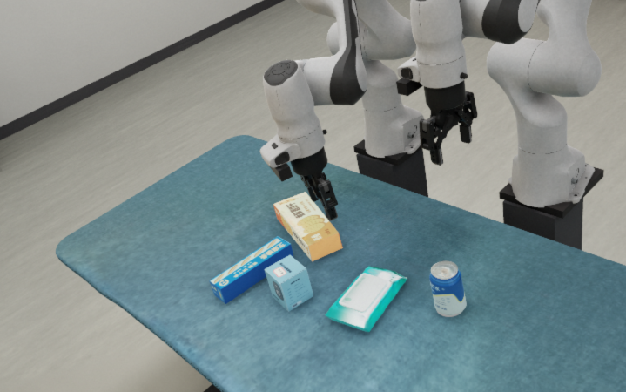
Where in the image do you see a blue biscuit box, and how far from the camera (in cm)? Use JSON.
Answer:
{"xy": [228, 286], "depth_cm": 153.9}

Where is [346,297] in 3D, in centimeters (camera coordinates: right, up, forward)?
(7.1, -21.8, 143.4)

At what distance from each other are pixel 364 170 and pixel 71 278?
1700 mm

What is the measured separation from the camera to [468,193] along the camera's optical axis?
300.1cm

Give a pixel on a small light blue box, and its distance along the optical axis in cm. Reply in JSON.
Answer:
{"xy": [285, 282], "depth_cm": 145.1}

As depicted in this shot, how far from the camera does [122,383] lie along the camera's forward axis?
8.024 ft

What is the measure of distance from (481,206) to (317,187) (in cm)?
168.4

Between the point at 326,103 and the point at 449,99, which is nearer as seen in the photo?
the point at 449,99

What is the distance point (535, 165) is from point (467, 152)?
1.749m

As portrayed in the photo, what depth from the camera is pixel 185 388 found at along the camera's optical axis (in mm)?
2367

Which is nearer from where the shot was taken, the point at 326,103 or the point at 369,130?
the point at 326,103

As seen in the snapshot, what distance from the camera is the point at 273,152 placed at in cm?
132.4

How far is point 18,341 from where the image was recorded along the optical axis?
276.0 cm

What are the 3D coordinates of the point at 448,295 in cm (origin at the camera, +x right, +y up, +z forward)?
(27.3, -20.0, 134.0)

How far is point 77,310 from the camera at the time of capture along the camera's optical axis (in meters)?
2.857

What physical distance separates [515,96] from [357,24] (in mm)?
408

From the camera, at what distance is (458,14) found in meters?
1.153

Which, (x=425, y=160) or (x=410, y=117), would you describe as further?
(x=425, y=160)

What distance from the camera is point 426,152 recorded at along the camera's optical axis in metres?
3.361
